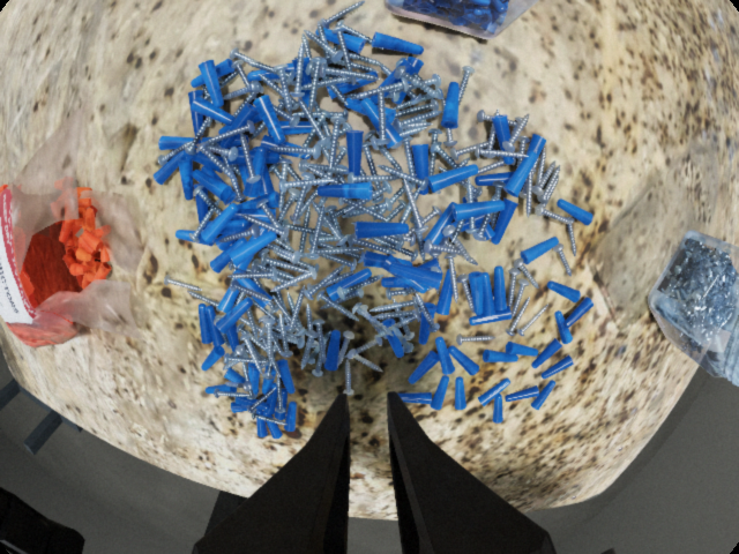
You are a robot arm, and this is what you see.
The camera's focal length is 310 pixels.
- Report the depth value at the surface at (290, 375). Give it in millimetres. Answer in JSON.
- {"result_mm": 208}
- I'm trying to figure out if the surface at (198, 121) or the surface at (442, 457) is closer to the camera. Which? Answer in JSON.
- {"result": "surface at (442, 457)"}
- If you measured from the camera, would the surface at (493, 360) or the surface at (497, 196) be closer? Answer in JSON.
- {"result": "surface at (497, 196)"}
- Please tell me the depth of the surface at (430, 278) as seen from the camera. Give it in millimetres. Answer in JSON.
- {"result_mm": 159}
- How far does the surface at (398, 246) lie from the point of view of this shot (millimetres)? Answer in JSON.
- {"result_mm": 168}
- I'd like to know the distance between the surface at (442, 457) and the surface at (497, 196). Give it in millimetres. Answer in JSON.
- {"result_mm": 138}
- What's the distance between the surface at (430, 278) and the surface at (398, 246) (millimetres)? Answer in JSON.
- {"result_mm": 25}
